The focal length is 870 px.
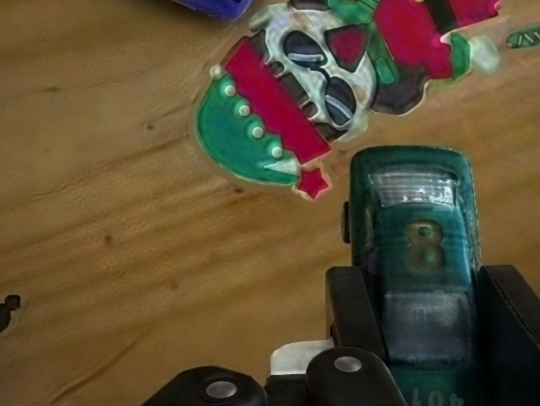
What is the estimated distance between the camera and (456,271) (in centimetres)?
16.4

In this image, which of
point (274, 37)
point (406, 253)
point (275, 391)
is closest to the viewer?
point (275, 391)

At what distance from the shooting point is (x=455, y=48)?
0.354 meters

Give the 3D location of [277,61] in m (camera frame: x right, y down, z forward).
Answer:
(0.003, -0.057, 0.351)

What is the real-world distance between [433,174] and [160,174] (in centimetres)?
19.0

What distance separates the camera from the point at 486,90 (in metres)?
0.356

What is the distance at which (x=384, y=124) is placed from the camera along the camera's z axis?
35.6cm

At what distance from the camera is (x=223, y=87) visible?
35.1 centimetres

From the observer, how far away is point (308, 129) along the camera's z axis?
354 millimetres

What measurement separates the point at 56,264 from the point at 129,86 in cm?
7.8

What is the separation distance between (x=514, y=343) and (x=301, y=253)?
213 mm

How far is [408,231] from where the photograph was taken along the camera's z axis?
16.7 cm

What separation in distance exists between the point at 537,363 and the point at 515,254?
0.235 m

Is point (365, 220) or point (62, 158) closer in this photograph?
point (365, 220)

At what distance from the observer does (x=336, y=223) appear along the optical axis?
1.176 ft

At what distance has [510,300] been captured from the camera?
152 mm

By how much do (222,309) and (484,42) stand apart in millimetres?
154

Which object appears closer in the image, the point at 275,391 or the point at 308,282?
the point at 275,391

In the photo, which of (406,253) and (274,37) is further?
(274,37)

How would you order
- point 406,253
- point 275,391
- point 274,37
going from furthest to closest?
point 274,37 > point 406,253 > point 275,391

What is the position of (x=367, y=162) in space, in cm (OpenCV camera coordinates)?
(2.0, -0.9, 18.2)

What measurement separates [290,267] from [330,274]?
0.642 ft

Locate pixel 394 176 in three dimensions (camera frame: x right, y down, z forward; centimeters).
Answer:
(2.6, -0.5, 18.0)
